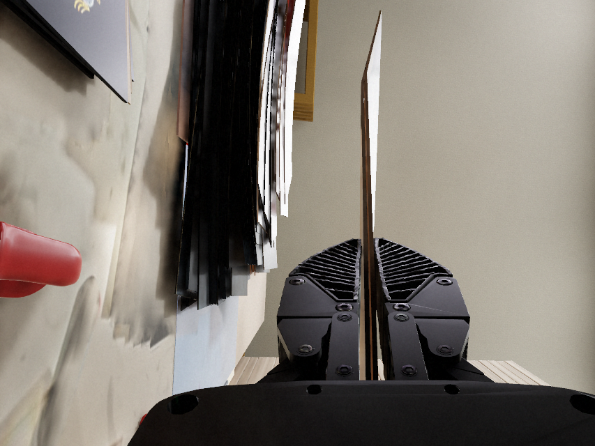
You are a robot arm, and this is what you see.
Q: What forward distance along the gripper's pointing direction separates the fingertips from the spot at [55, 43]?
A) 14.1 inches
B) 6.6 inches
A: B
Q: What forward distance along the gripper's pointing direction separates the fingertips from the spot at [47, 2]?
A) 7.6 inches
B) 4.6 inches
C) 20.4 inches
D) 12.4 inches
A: B
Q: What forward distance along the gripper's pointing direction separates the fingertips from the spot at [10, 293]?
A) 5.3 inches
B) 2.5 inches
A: B
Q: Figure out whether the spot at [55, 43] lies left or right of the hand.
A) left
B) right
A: A
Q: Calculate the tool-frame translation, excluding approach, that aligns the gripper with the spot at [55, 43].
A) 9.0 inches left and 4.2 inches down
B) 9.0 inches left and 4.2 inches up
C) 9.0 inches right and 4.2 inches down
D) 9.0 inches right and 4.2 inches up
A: B
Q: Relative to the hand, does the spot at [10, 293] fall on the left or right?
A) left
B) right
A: A
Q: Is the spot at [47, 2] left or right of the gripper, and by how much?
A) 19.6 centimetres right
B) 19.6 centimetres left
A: B
